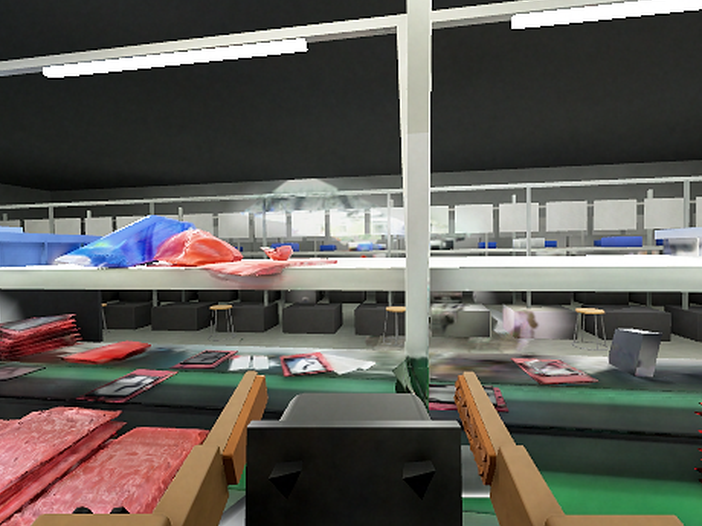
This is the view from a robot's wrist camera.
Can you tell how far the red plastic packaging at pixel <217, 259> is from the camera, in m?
0.788 metres.
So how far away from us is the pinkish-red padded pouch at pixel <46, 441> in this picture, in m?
0.709 metres.
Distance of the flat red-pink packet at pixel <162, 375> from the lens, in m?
1.413 metres.
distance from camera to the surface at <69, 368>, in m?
1.556 metres.
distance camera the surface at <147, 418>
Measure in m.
1.049 metres.
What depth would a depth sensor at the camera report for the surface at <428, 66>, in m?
0.580 metres.
